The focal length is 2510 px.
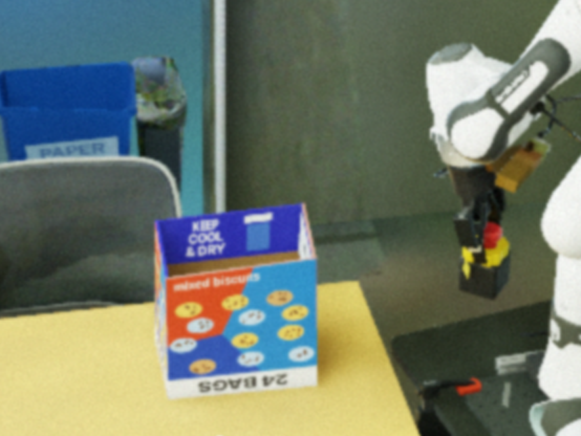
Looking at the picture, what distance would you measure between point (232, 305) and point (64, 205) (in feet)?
1.45

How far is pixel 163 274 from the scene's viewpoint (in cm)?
379.4

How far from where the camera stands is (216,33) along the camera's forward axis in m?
5.66

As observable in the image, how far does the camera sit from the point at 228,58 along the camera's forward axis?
18.977 ft

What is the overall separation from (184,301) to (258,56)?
81.43 inches

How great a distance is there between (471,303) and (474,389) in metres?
1.99

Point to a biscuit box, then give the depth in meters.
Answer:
[245,327], 3.847 meters

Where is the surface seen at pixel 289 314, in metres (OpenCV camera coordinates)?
(-0.001, 0.148, 3.854)

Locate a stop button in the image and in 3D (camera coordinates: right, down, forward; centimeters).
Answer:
(482,283), at (30.2, 10.4, 394.5)

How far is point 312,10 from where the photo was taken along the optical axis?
5.76 metres

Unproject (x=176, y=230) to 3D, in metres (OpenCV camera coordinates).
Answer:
(-0.177, 0.019, 3.909)

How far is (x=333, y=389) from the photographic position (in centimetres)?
391.9

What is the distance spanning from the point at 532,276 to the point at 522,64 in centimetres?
236.2

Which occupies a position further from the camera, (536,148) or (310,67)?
(310,67)

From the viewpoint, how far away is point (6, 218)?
161.72 inches

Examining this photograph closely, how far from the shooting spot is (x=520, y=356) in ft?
12.79

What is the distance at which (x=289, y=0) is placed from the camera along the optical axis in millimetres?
5734
